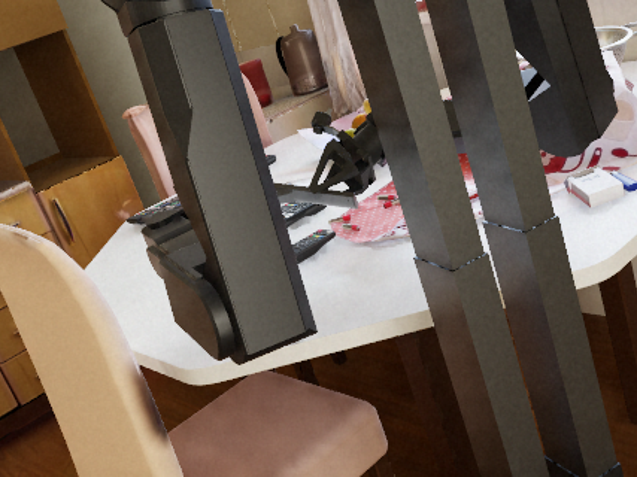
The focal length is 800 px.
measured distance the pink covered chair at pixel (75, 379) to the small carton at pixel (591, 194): 86.7 centimeters.
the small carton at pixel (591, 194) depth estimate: 119.7 centimeters.
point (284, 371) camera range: 272.7 centimeters.
